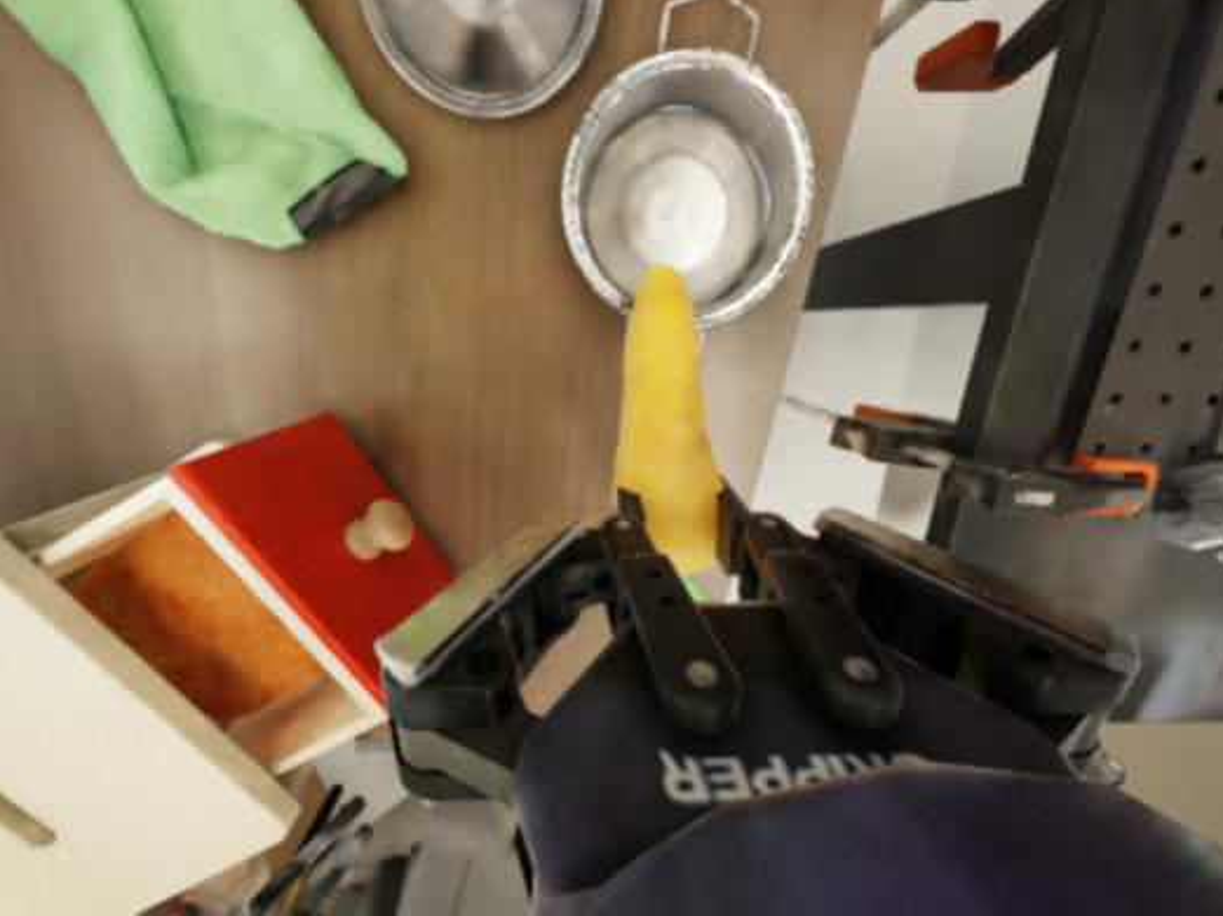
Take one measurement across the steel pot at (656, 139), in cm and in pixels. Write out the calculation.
Physical span ≈ 9.8 cm
Opposite edges: (596, 96), (797, 247)
Apparent span = √((797 − 596)² + (247 − 96)²) = 251 px
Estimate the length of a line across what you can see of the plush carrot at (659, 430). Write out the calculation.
Physical span ≈ 3.0 cm
Opposite edges: (622, 427), (708, 434)
Apparent span = √((708 − 622)² + (434 − 427)²) = 86 px
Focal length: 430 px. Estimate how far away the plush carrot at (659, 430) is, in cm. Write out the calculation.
Distance from the camera = focal length × physical span ÷ apparent span = 430 × 3.0 ÷ 86 = 15.0 cm
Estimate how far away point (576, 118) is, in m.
0.191
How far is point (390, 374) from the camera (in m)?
0.222
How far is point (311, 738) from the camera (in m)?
0.170
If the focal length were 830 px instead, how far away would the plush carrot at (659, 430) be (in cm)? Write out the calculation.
Distance from the camera = focal length × physical span ÷ apparent span = 830 × 3.0 ÷ 86 = 29.0 cm
